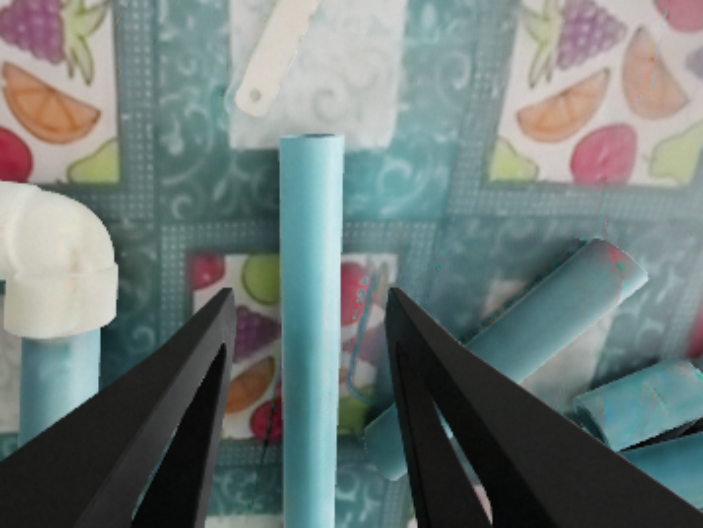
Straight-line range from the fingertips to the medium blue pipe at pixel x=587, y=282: 9.7 cm.
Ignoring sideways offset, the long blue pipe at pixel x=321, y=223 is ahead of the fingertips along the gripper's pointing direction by 1.8 cm.
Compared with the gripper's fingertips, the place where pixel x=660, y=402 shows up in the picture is lower.
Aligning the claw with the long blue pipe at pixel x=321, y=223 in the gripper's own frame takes 0.4 cm right and 1.6 cm up.
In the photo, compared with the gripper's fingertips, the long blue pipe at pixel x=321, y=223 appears higher.
